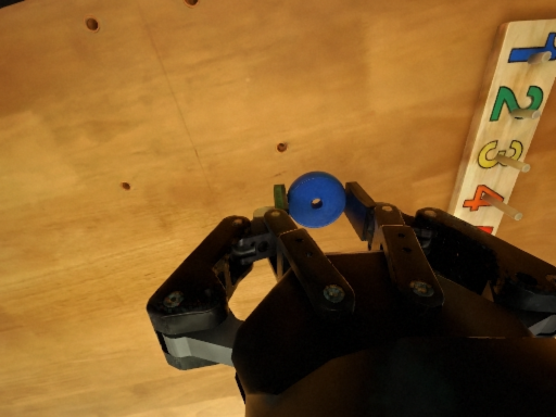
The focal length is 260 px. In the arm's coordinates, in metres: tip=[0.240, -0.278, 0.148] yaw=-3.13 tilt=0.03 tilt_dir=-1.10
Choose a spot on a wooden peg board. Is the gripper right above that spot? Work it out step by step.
Wooden peg board: at (519, 45)
Where the gripper would land: (299, 161)
Gap right in the image ~ 0.171 m
Gap up in the image ~ 0.091 m
Image right, in the arm's axes = (cos(yaw), sin(yaw)) = (cos(-3.13), sin(-3.13)) = (-1.000, -0.012)
Image up, in the arm's axes = (-sin(yaw), cos(yaw)) = (0.012, -1.000)
Move = gap right * image right + gap up * image up = 0.171 * (-1.000, -0.012) + 0.091 * (0.012, -1.000) = (-0.170, -0.093) m
Target = tip + move = (0.240, -0.278) + (-0.170, -0.093) = (0.070, -0.371) m
Length of the move = sqrt((-0.170)**2 + (-0.093)**2) = 0.194 m
Lined up (within 0.02 m)? 0.194 >= 0.02, so no
